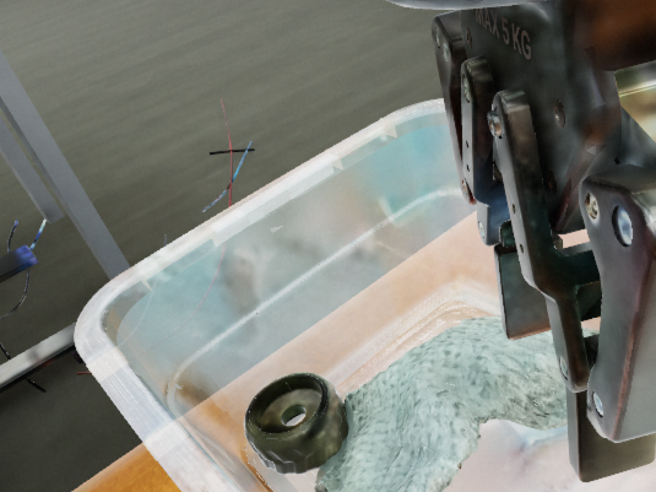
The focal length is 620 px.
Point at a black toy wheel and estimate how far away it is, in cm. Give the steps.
Position in the image: (276, 407)
Edges: (251, 446), (342, 401)
Size in the image = sqrt((342 - 251)^2 + (446 - 401)^2) = 102 px
Actual size ≈ 5.7 cm
Distance = focal length * actual size / size in the image = 620 * 5.7 / 102 = 34.6 cm
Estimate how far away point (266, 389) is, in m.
0.373
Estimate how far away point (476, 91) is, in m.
0.143
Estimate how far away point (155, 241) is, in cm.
163.5
